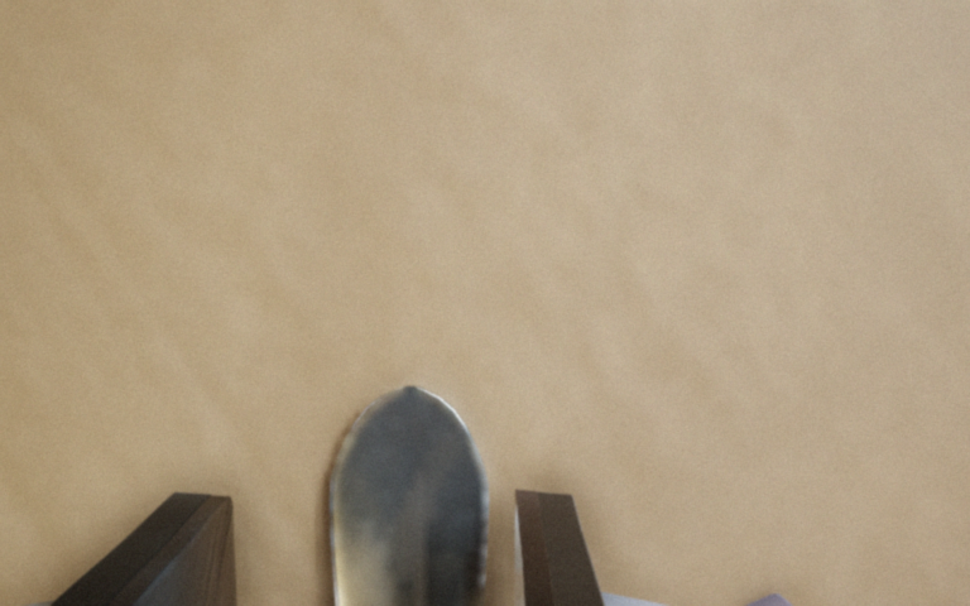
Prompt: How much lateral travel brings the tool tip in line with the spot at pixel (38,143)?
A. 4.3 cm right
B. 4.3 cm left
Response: B. 4.3 cm left

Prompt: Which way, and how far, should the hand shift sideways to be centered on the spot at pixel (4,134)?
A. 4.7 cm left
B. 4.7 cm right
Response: A. 4.7 cm left

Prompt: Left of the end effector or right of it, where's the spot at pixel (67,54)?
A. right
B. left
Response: B. left

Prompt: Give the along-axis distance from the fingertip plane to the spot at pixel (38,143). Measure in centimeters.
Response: 0.5 cm

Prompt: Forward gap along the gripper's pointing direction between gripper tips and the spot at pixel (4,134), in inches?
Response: 0.2 in

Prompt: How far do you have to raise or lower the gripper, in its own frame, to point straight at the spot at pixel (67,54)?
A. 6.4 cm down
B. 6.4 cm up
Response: B. 6.4 cm up

